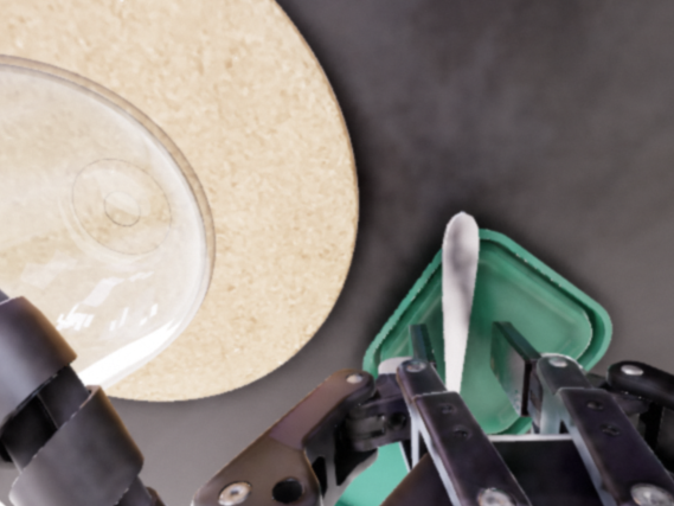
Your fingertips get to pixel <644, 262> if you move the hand 3.1 in right, 1.3 in up and 0.5 in forward.
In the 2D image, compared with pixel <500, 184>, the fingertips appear lower.
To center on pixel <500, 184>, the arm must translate right.
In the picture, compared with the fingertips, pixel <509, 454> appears lower.
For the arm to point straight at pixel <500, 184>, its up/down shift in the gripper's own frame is 2.6 in up.
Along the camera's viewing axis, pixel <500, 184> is 6.1 in out.
